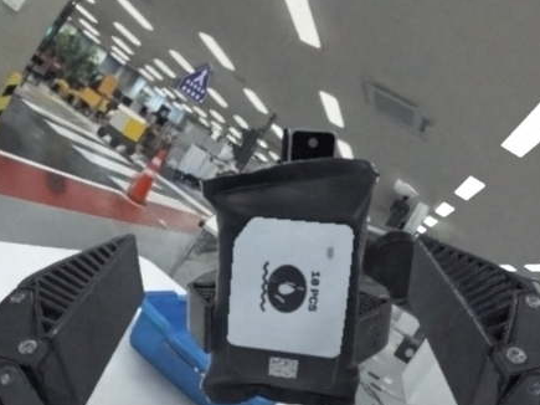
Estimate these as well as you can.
- What is the Euclidean distance between point (x=314, y=268) and the black packet at (x=312, y=239) (centimetres)?
- 1.4 centimeters.
- Depth to the black packet at (x=312, y=239), please. Measure in centimetres.
- 18.3 centimeters.
- quick check: point (x=423, y=308) or point (x=75, y=398) closer to cam?
- Point (x=75, y=398).
- Give the 3D distance separating point (x=462, y=345) and point (x=293, y=373). Measure in centimetres.
- 11.8 centimeters.
- Tell me whether point (x=225, y=235) is closer to the camera than point (x=462, y=345).
- No.
